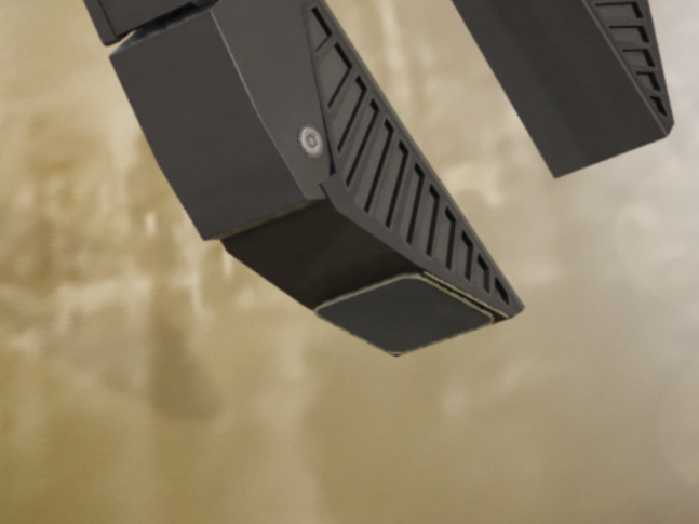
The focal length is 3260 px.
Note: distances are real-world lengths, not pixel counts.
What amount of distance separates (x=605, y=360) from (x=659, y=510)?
0.159ft

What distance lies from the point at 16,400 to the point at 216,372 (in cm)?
4.6

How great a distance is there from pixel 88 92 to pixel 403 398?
0.457ft

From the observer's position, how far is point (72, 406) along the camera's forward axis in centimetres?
74.8

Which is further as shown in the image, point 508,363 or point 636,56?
point 508,363

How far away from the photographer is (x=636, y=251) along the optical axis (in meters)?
0.777

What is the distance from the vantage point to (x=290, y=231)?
52.9 centimetres

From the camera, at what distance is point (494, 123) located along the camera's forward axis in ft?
2.673

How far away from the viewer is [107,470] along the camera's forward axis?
0.733 m

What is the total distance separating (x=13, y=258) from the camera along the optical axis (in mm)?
787

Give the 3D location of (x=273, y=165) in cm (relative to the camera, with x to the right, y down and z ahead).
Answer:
(-1.2, -1.5, 51.7)

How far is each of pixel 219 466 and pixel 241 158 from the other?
8.71 inches

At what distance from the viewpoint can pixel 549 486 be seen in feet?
2.369

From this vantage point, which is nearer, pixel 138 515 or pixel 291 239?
pixel 291 239

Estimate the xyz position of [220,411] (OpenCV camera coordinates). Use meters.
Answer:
(-0.029, 0.034, 0.745)

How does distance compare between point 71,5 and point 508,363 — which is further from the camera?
point 71,5

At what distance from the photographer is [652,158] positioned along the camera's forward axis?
80.2 centimetres

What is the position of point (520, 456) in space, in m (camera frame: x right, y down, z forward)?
(0.038, 0.044, 0.729)

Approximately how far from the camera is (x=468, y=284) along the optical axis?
1.767ft

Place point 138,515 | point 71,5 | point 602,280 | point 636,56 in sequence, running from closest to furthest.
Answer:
point 636,56, point 138,515, point 602,280, point 71,5

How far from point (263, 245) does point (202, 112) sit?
0.027 m

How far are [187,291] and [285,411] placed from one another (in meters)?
0.048

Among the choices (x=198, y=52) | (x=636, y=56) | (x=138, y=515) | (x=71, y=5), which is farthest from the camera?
(x=71, y=5)
